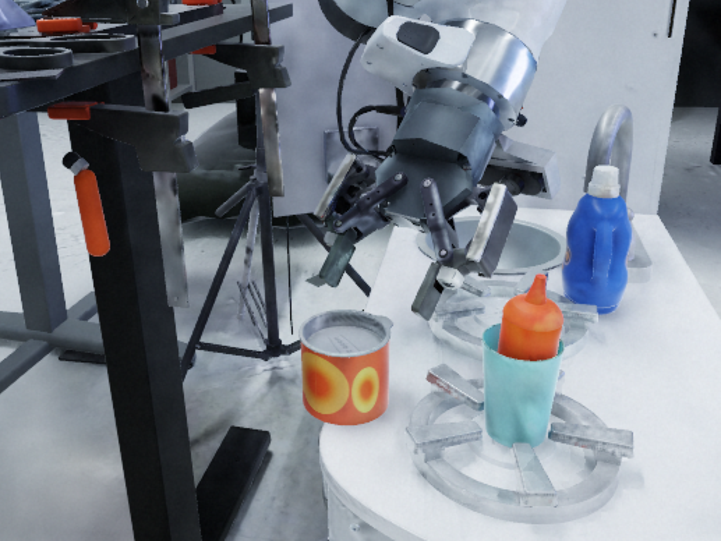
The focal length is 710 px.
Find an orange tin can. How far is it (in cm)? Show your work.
Location: (336, 398)
Edge pixels: (302, 385), (388, 381)
Span in pixels = √((388 − 302)² + (385 − 381)²) = 86 px
True span ≈ 6.1 cm
Distance from the camera = focal length × true span ÷ span in pixels = 710 × 6.1 ÷ 86 = 50.4 cm
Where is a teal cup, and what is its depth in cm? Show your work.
Location: (533, 395)
Edge pixels: (484, 380), (555, 395)
Span in pixels = √((555 − 484)² + (395 − 380)²) = 73 px
True span ≈ 4.3 cm
Distance from the camera = focal length × true span ÷ span in pixels = 710 × 4.3 ÷ 73 = 41.8 cm
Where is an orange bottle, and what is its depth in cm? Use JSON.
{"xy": [545, 343], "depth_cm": 41.9}
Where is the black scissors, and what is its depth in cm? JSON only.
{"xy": [24, 53], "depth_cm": 46.0}
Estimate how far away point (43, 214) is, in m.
1.407
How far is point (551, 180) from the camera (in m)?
0.578
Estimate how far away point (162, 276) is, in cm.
76.3
